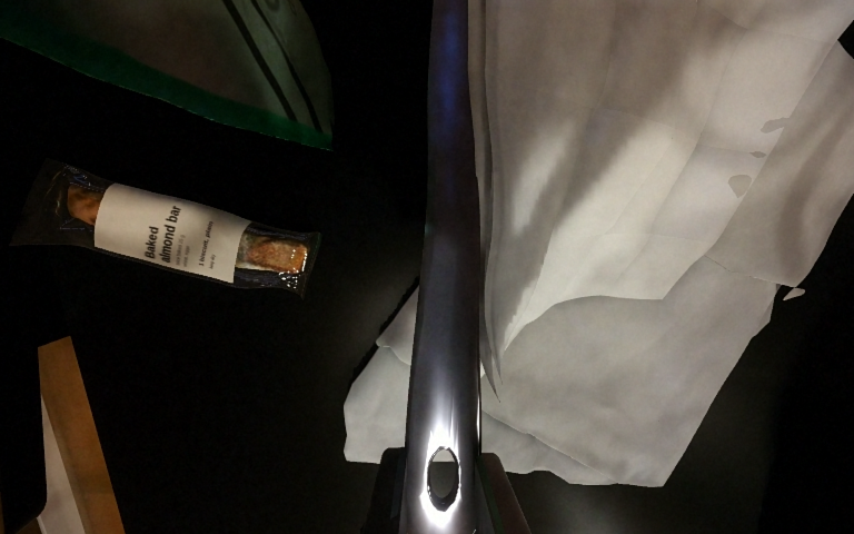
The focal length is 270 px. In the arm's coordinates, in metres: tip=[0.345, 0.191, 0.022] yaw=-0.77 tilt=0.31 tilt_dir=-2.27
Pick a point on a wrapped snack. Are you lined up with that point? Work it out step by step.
Wrapped snack: at (63, 199)
Where the gripper would land: (429, 326)
Error right in the image ≈ -0.191 m
Error up in the image ≈ 0.075 m
Image right, in the arm's axes = (cos(yaw), sin(yaw)) = (cos(-0.77), sin(-0.77)) = (0.718, -0.696)
Image up, in the arm's axes = (-sin(yaw), cos(yaw)) = (0.696, 0.718)
Move = error right * image right + error up * image up = -0.191 * (0.718, -0.696) + 0.075 * (0.696, 0.718) = (-0.085, 0.187) m
Target = tip + move = (0.345, 0.191) + (-0.085, 0.187) = (0.260, 0.378) m
Length of the move = sqrt((-0.085)^2 + 0.187^2) = 0.205 m
Lined up (within 0.02 m)? 0.205 >= 0.02, so no
